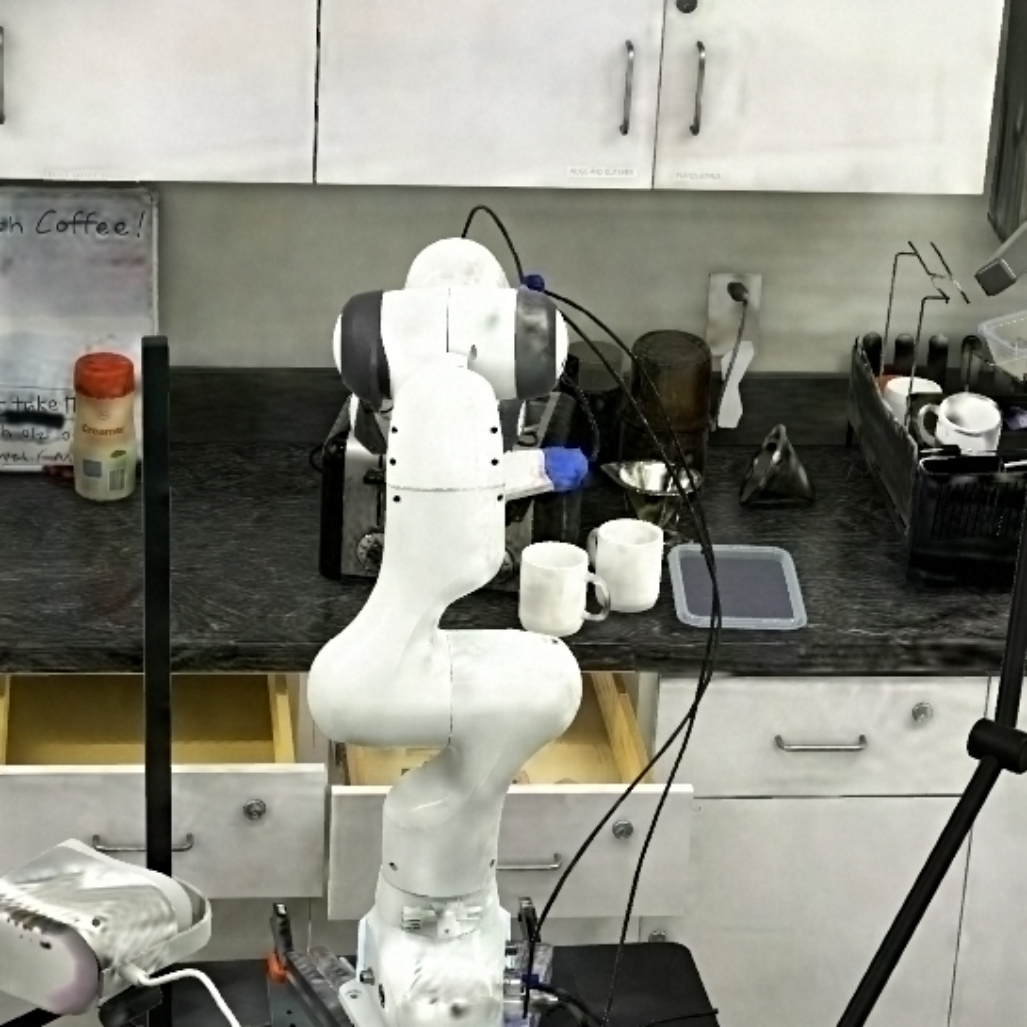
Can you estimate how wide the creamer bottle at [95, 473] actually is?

Probably around 0.08 metres.

